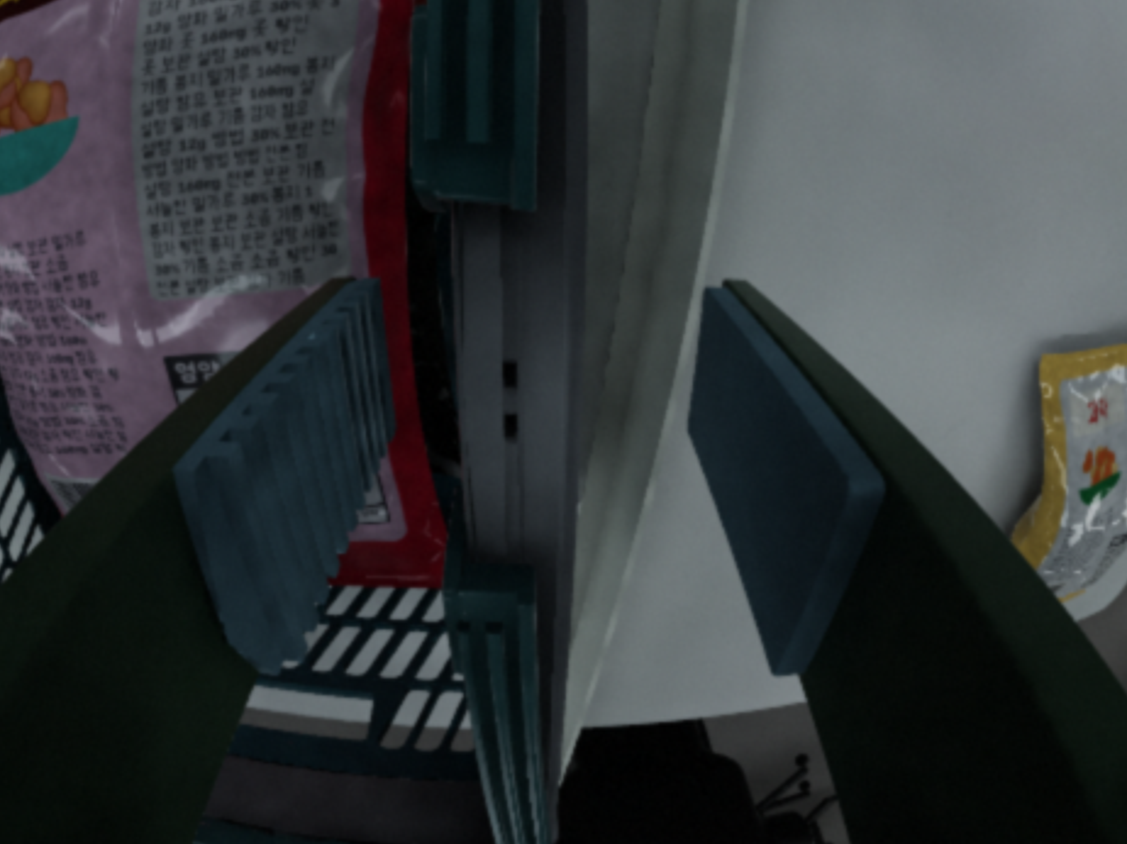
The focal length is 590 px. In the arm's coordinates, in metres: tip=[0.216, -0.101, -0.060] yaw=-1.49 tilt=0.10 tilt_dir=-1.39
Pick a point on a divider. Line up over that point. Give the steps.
Divider: pixel (615, 532)
Going straight down, the gripper lands at: (532, 330)
Offset right in the picture ≈ 0.044 m
Offset up in the picture ≈ -0.138 m
Picture right, in the arm's axes = (cos(yaw), sin(yaw)) = (cos(-1.49), sin(-1.49)) = (0.081, -0.997)
Picture up, in the arm's axes = (-sin(yaw), cos(yaw)) = (0.997, 0.081)
Move = offset right · picture right + offset up · picture up = 0.044 · (0.081, -0.997) + (-0.138) · (0.997, 0.081) = (-0.134, -0.055) m
Target = tip + move = (0.216, -0.101) + (-0.134, -0.055) = (0.082, -0.156) m
Length of the move = √((-0.134)² + (-0.055)²) = 0.145 m
Already lined up (within 0.02 m)? 0.145 ≥ 0.02, so no
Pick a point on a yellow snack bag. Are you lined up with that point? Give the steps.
Yellow snack bag: pixel (1103, 384)
Going straight down, the gripper lands at: (532, 330)
Offset right in the picture ≈ 0.372 m
Offset up in the picture ≈ -0.079 m
Picture right, in the arm's axes = (cos(yaw), sin(yaw)) = (cos(-1.49), sin(-1.49)) = (0.081, -0.997)
Picture up, in the arm's axes = (-sin(yaw), cos(yaw)) = (0.997, 0.081)
Move = offset right · picture right + offset up · picture up = 0.372 · (0.081, -0.997) + (-0.079) · (0.997, 0.081) = (-0.049, -0.377) m
Target = tip + move = (0.216, -0.101) + (-0.049, -0.377) = (0.167, -0.478) m
Length of the move = √((-0.049)² + (-0.377)²) = 0.380 m
Lined up (within 0.02 m)? 0.380 ≥ 0.02, so no
